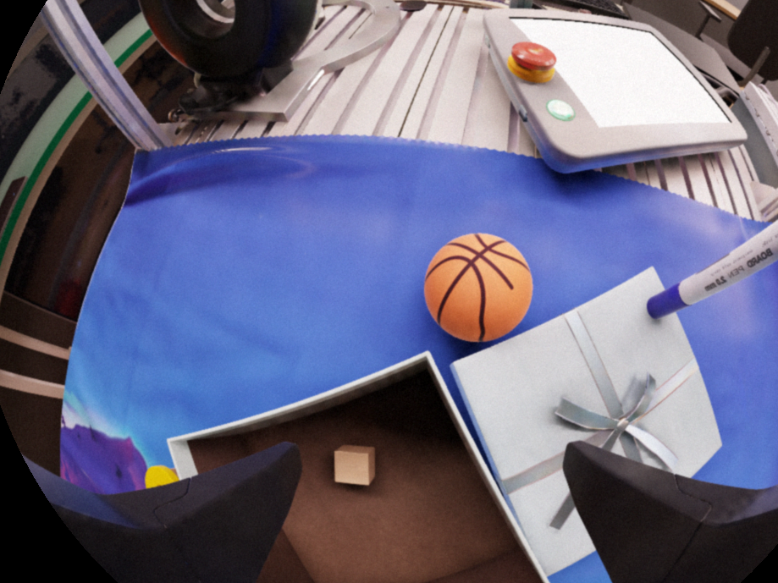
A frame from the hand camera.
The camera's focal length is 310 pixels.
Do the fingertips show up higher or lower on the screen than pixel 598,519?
Higher

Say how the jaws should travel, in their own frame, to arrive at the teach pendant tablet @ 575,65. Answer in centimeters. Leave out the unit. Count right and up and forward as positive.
14.3, 24.6, 17.2

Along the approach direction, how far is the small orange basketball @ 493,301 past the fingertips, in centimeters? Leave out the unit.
7.1

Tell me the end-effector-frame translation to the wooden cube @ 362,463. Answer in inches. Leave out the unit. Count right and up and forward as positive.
-1.5, -2.1, 2.8

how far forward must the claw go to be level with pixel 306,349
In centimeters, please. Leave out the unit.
11.6

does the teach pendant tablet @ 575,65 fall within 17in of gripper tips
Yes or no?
Yes

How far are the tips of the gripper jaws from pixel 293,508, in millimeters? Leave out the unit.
154

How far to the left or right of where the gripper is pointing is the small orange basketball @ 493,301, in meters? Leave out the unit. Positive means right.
0.029

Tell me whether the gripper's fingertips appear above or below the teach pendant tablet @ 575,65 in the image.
Below

